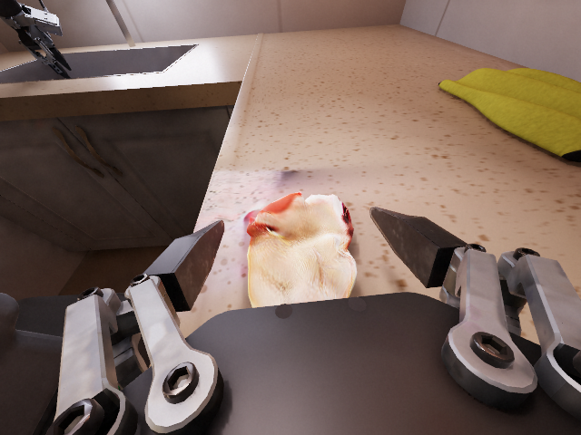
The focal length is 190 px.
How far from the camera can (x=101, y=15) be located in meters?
0.78

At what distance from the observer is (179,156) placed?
615mm

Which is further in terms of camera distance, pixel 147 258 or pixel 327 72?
pixel 147 258

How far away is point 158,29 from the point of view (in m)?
0.81

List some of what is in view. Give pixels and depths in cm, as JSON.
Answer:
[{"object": "yellow cloth", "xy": [511, 99], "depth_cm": 25.7}]

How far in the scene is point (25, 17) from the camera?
0.47 metres

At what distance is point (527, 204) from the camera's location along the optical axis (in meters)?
0.18

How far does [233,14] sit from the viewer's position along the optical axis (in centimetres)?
79.0

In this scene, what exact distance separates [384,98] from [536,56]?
1.193 feet

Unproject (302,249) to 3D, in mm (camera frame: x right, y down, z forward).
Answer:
(8, 21, 123)

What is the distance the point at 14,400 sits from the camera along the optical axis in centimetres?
33.4

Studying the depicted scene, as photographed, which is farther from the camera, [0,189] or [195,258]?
[0,189]

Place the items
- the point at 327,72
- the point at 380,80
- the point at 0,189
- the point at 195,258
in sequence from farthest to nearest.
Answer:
the point at 0,189 → the point at 327,72 → the point at 380,80 → the point at 195,258

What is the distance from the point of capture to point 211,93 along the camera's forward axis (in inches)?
17.94

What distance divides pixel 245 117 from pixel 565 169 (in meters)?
0.40

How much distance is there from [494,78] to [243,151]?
0.42m

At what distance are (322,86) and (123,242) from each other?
1.14 m

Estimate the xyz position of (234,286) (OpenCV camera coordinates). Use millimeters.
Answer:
(-41, 51, 142)
